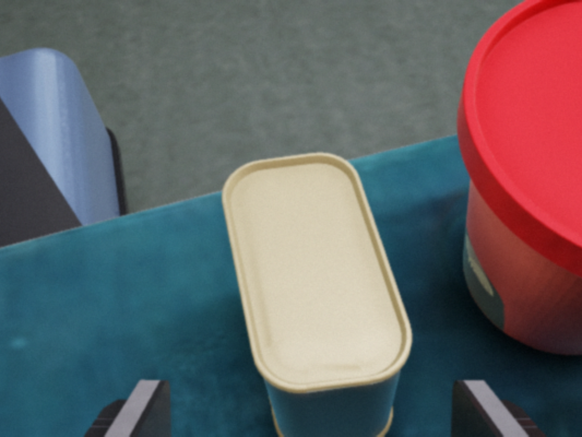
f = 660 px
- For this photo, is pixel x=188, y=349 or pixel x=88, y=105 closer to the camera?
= pixel x=188, y=349
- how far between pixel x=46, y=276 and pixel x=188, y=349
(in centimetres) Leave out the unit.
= 8.3
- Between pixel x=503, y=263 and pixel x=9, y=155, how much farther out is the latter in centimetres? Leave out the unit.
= 26.9
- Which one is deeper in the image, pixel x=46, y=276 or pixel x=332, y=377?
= pixel x=46, y=276
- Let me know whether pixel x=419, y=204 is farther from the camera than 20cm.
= yep
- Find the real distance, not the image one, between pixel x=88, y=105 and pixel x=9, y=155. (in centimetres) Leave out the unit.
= 48.3
